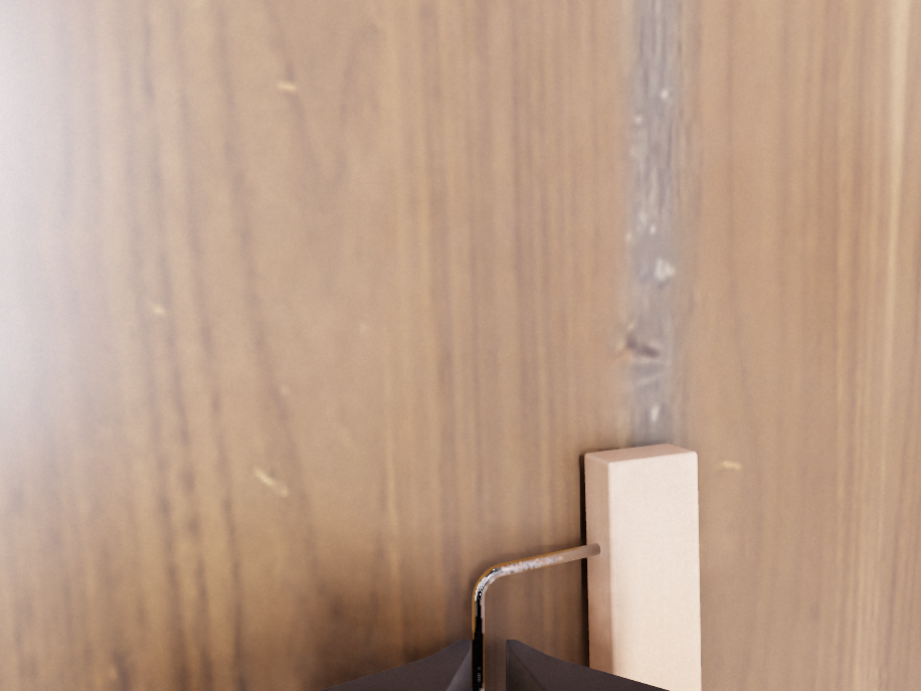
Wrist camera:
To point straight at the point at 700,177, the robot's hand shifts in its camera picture up.
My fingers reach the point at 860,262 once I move 0.12m right, 0.10m up and 0.07m forward.
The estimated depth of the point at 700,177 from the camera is 0.21m.
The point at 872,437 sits 0.15m from the gripper's fingertips.
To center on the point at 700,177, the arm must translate right.
